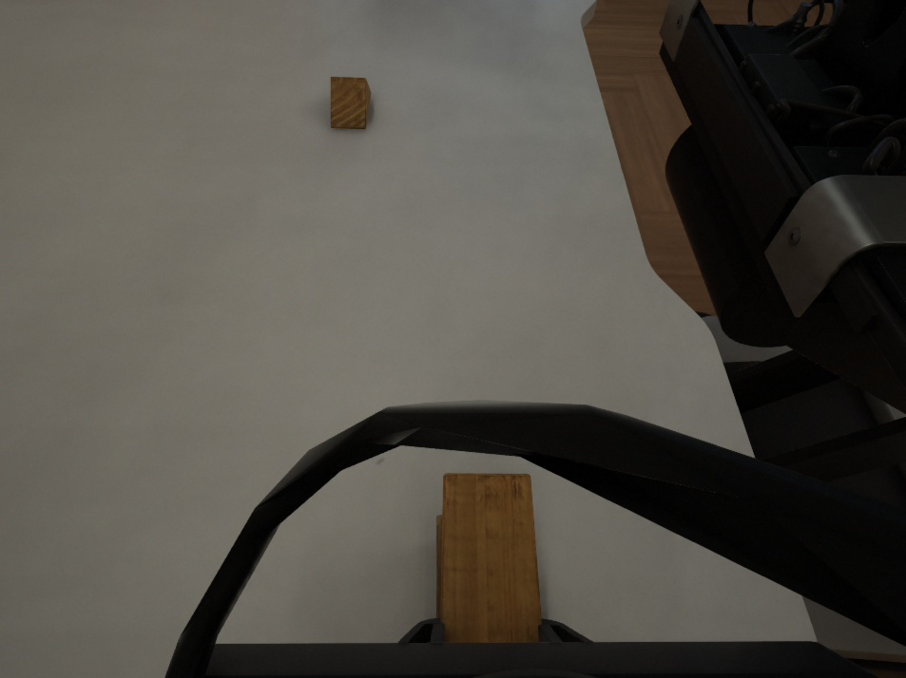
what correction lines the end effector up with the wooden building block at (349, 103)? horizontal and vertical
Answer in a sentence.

To point right at the wooden building block at (349, 103), I need to shift 8.4 cm to the left and 28.9 cm up.

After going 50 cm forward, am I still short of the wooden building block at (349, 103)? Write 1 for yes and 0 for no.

0

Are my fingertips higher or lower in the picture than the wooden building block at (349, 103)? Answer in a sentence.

The fingertips are lower in the picture.

